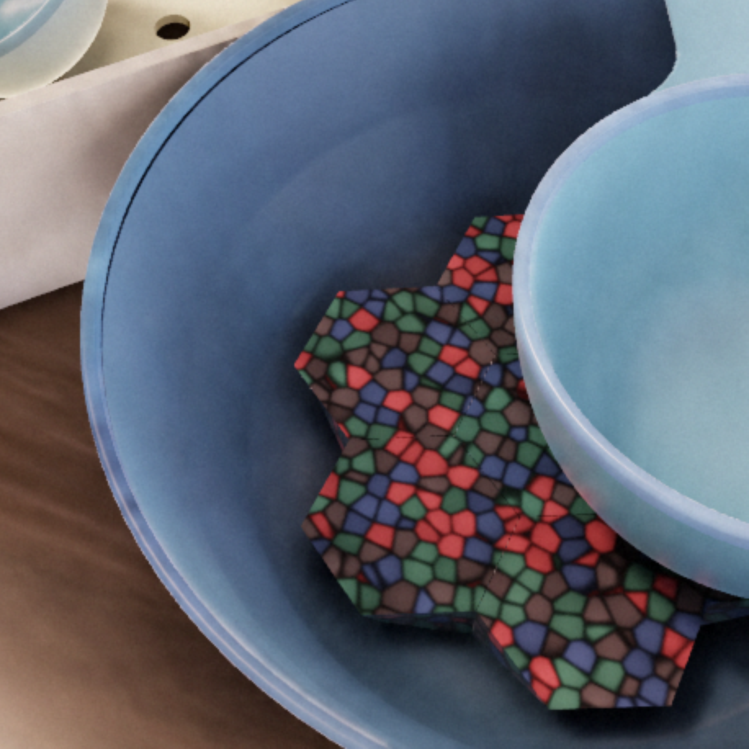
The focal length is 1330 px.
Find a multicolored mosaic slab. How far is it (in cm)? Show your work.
Pixel: (424, 545)
Edge pixels: (322, 490), (498, 562)
Apparent size = √((498 - 322)² + (562 - 490)²) = 190 px
Physical size ≈ 3.6 cm
Depth = focal length × physical size / apparent size = 1330 × 3.6 / 190 = 25.2 cm
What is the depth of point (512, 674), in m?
0.25
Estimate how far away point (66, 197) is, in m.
0.29
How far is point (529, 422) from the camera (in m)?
0.26
